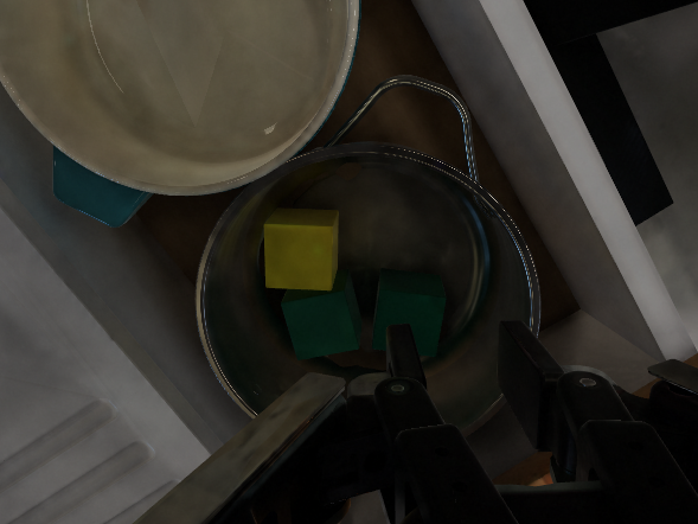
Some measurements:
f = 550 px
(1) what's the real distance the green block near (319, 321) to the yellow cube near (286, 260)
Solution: 3.2 centimetres
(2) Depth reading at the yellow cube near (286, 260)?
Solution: 23.4 centimetres
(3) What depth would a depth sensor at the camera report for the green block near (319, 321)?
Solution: 24.2 centimetres
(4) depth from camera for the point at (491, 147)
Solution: 24.6 centimetres
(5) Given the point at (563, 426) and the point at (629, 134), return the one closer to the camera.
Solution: The point at (563, 426)
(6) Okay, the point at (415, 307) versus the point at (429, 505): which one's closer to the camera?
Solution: The point at (429, 505)
